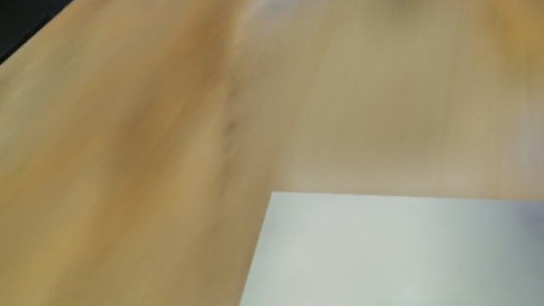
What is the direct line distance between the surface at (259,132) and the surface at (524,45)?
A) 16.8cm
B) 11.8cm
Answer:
A) 16.8cm
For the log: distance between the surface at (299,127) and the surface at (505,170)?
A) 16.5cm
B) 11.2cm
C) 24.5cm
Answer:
B) 11.2cm
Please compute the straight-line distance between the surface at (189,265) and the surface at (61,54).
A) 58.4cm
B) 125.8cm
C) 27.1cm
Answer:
C) 27.1cm
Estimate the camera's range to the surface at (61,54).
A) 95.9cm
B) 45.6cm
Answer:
B) 45.6cm
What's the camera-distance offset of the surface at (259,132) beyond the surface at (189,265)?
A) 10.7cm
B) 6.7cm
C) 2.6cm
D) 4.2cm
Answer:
B) 6.7cm
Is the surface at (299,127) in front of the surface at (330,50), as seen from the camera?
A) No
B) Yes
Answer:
B) Yes
